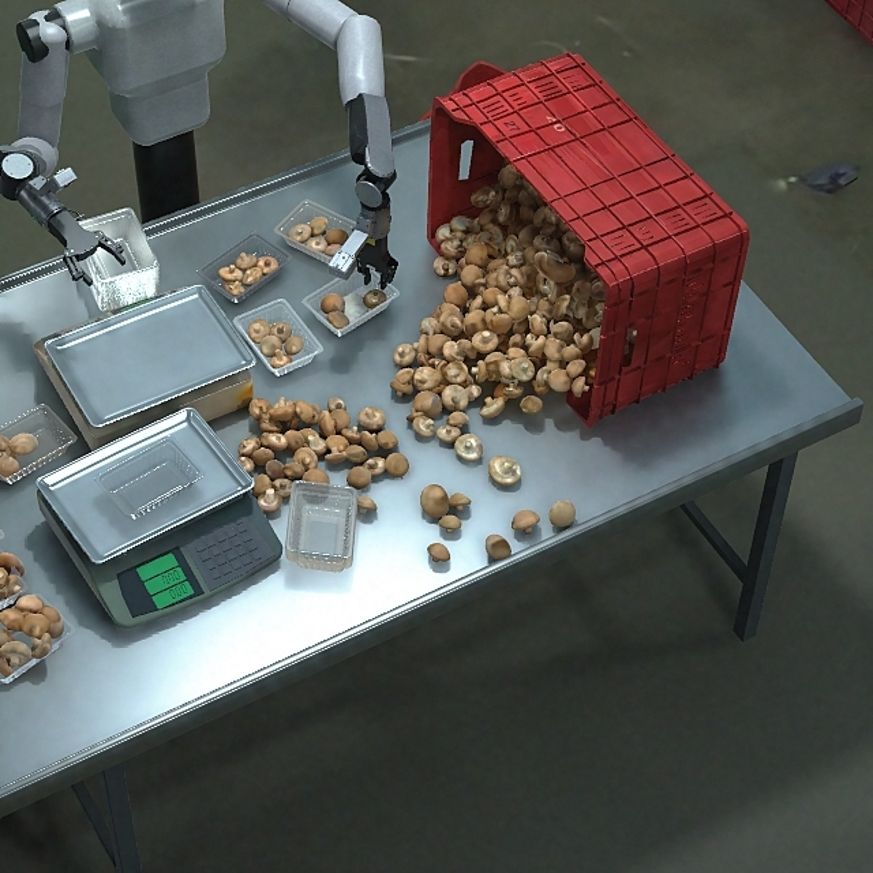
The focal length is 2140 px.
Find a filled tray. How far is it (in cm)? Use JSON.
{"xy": [257, 248], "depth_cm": 436.6}
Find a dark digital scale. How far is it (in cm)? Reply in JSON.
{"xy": [193, 550], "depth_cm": 379.7}
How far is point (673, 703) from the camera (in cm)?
459.3
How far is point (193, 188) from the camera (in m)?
4.551
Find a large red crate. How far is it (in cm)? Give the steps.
Position in the image: (569, 105)
Endpoints: (464, 90), (705, 369)
Size in the image = √((705 - 464)² + (369 - 90)²) = 369 px
Physical size ≈ 71.0 cm
Depth = focal length · physical size / size in the image = 2140 · 71.0 / 369 = 411.8 cm
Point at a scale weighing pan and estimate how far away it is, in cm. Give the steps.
Position in the image: (124, 383)
Endpoints: (66, 387), (230, 321)
Size in the image = √((230 - 66)² + (387 - 321)²) = 177 px
Physical size ≈ 33.8 cm
Depth = focal length · physical size / size in the image = 2140 · 33.8 / 177 = 408.7 cm
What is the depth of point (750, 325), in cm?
427.1
